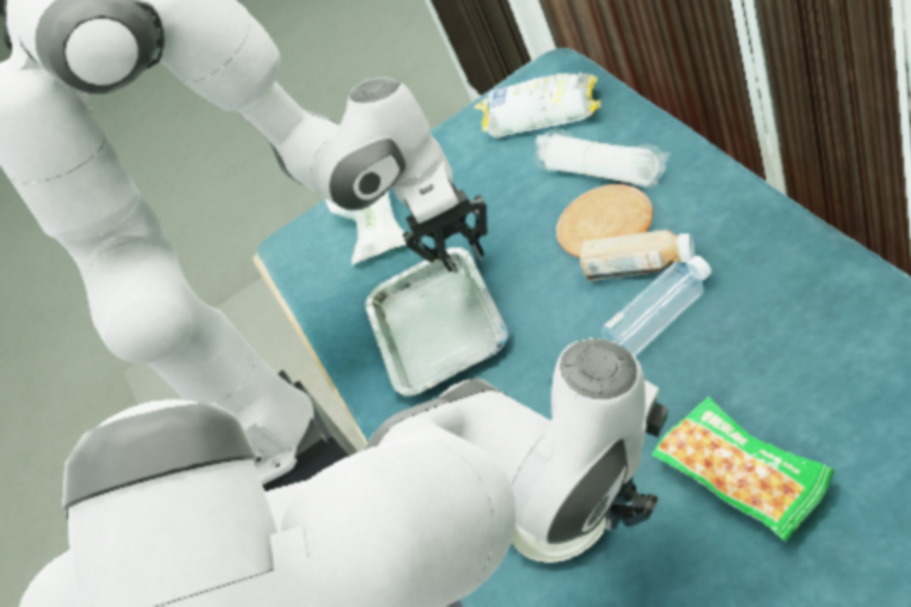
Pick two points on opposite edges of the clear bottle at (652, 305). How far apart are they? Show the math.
True span: about 5.6 cm
Edge pixels: (641, 293), (669, 323)
Span in the image = sqrt((669 - 641)^2 + (323 - 293)^2) = 41 px
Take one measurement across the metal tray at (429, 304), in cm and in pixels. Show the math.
True span: about 18.4 cm
Edge pixels: (378, 348), (489, 293)
Span in the image = sqrt((489 - 378)^2 + (348 - 293)^2) = 124 px
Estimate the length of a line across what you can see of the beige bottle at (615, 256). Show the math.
True span: about 14.3 cm
Edge pixels: (580, 262), (678, 248)
Span in the image = sqrt((678 - 580)^2 + (262 - 248)^2) = 99 px
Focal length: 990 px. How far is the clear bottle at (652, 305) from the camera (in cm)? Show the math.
Distance from the camera = focal length * true span / span in the image = 990 * 5.6 / 41 = 135.2 cm
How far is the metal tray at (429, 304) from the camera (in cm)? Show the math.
Distance from the camera = focal length * true span / span in the image = 990 * 18.4 / 124 = 146.9 cm
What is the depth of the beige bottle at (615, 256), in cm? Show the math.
Distance from the camera = focal length * true span / span in the image = 990 * 14.3 / 99 = 143.0 cm
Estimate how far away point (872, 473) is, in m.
1.13
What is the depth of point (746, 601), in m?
1.07
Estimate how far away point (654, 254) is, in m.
1.41
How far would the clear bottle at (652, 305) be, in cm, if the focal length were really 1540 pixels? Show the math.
Distance from the camera = focal length * true span / span in the image = 1540 * 5.6 / 41 = 210.3 cm
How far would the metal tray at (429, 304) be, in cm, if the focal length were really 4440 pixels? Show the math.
Distance from the camera = focal length * true span / span in the image = 4440 * 18.4 / 124 = 658.8 cm
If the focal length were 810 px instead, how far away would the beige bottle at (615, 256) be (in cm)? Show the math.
Distance from the camera = focal length * true span / span in the image = 810 * 14.3 / 99 = 117.0 cm
